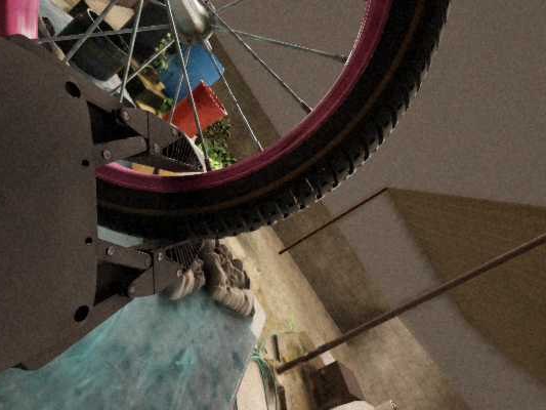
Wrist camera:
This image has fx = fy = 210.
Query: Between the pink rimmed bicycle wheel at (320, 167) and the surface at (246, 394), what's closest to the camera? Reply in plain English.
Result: The pink rimmed bicycle wheel at (320, 167) is closer.
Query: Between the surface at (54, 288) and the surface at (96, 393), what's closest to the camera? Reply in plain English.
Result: The surface at (54, 288) is closer.
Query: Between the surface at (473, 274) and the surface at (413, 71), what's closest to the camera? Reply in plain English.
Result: The surface at (413, 71) is closer.
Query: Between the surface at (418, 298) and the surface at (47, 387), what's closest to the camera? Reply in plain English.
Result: The surface at (47, 387) is closer.
